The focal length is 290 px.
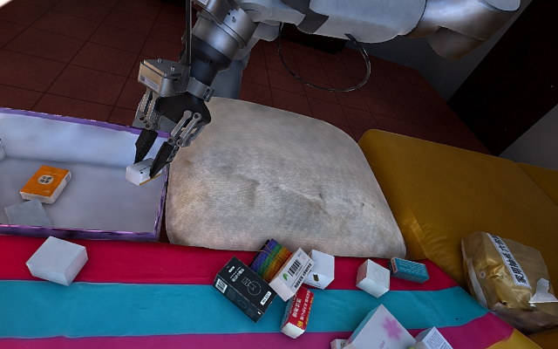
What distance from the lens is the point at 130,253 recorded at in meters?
0.422

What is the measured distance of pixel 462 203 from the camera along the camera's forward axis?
0.769m

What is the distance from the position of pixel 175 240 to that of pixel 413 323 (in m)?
0.426

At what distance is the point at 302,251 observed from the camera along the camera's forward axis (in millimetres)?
455

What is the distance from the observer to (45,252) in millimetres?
356

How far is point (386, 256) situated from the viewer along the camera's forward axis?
0.590 metres

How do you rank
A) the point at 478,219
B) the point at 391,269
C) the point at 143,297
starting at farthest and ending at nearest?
the point at 478,219
the point at 391,269
the point at 143,297

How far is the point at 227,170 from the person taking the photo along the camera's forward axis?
0.513 m

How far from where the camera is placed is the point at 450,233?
2.202 ft

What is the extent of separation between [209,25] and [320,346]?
46.1cm

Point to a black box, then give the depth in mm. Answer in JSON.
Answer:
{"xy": [233, 283], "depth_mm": 402}

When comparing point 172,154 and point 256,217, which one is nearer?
point 172,154

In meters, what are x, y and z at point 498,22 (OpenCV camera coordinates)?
(0.323, -0.224, 0.429)

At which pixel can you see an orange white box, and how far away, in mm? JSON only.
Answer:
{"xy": [38, 186], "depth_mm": 533}

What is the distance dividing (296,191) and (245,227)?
0.116 m

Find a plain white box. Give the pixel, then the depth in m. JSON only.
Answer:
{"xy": [57, 252], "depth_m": 0.361}

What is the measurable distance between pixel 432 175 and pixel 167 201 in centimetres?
70.1

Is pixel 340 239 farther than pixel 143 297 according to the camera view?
Yes

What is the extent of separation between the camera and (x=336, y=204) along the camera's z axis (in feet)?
1.840

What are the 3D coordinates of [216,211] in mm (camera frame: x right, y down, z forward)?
(-103, 61, 479)
